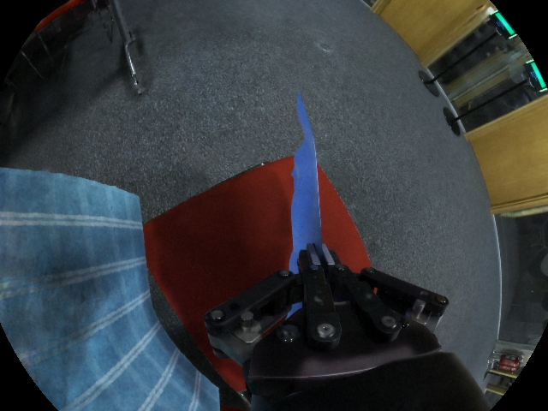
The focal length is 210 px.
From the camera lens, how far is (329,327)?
0.06 metres

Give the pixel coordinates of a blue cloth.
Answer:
(308, 198)

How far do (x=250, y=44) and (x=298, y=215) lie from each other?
4.150ft

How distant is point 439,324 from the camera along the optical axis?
1037 mm

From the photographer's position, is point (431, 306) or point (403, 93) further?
point (403, 93)

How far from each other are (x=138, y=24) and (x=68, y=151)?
1.07 metres

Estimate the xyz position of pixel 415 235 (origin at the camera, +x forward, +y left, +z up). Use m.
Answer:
(1.056, -0.880, -0.189)

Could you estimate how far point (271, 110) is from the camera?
944 mm

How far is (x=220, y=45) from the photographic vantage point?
3.112 ft

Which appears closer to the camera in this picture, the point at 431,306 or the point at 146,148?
the point at 431,306

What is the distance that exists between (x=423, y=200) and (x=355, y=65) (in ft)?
3.55

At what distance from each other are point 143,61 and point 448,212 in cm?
233.9

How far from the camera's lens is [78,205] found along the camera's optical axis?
152 millimetres

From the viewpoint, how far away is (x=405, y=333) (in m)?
0.06

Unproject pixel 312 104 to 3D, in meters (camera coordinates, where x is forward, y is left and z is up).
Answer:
(1.013, -0.213, 0.553)

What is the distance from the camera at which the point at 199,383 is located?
237 mm

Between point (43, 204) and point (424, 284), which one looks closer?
point (43, 204)

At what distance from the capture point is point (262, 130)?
91.3 cm
